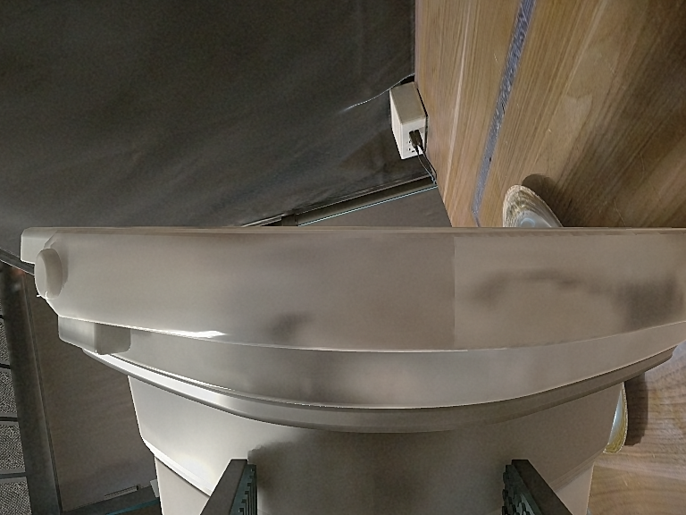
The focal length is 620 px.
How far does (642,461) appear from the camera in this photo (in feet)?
1.739

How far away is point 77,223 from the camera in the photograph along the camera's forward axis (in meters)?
1.136

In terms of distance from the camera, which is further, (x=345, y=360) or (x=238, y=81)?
(x=238, y=81)

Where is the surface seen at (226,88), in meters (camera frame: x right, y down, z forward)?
(-0.168, -0.243, 0.896)

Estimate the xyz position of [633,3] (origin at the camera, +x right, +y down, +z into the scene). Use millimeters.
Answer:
(154, -135, 329)

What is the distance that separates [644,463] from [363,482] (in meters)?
0.460

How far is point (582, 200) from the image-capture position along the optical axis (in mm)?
482

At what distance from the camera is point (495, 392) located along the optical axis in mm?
141

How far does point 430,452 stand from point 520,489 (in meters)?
0.028

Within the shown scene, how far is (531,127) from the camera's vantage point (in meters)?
0.544

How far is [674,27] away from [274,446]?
0.903 ft

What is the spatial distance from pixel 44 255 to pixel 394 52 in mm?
832

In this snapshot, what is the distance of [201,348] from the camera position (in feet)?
0.500

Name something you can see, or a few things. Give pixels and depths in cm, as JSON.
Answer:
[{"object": "white power outlet box", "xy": [407, 103], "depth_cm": 101.6}]

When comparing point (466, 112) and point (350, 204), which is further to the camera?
point (350, 204)

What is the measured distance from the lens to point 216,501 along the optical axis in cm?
15.9

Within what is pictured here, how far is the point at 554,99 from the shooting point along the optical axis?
0.475m

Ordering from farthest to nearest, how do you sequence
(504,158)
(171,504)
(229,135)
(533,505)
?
(229,135) → (504,158) → (171,504) → (533,505)
